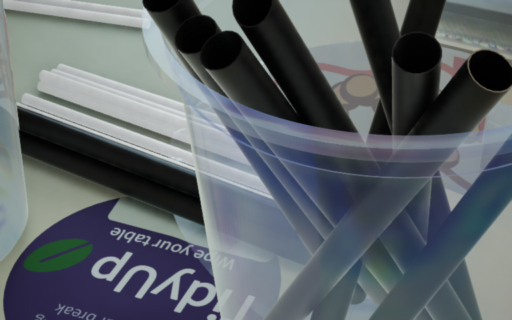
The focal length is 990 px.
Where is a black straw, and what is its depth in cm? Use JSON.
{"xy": [181, 183], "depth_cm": 45.2}
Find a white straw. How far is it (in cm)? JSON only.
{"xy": [104, 109], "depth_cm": 52.8}
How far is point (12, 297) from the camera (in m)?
0.42
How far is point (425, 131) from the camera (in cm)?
23.3
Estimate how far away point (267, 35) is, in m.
0.24
